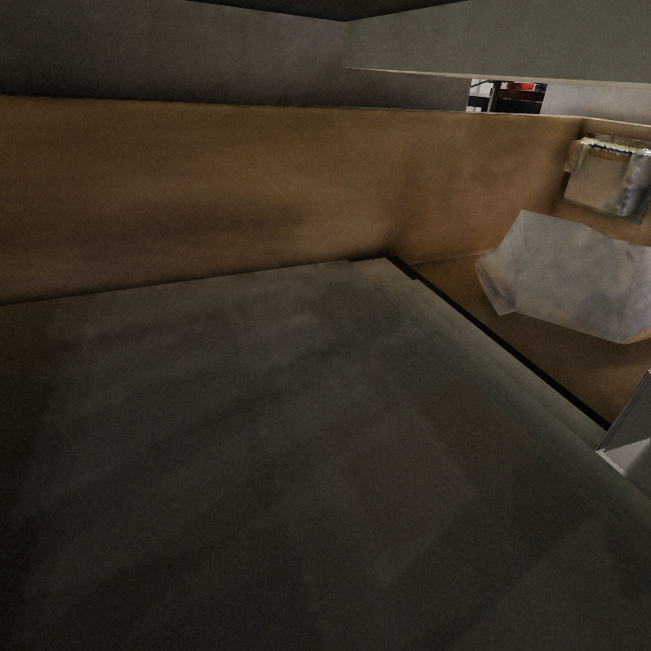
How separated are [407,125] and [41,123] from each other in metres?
0.15

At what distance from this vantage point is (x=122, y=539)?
6.8 cm

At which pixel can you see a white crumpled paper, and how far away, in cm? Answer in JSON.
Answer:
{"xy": [568, 266], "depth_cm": 14.7}

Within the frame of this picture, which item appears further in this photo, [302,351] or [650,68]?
[302,351]

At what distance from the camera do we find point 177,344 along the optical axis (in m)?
0.11

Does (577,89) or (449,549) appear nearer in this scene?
(449,549)

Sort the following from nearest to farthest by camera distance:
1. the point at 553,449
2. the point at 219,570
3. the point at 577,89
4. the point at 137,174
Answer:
1. the point at 219,570
2. the point at 553,449
3. the point at 137,174
4. the point at 577,89

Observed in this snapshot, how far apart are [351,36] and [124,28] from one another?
0.304 ft

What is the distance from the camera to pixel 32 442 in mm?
83

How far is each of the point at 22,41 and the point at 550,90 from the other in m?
0.29

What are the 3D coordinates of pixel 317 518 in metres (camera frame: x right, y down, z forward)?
(-0.001, 0.032, 0.071)

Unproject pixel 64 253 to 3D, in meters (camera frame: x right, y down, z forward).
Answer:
(-0.102, -0.030, 0.160)

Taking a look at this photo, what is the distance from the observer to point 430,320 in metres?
0.15

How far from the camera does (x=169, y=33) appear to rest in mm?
150

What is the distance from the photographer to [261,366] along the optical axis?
0.335ft

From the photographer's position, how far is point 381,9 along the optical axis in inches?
5.22

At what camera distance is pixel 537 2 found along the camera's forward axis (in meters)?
0.08
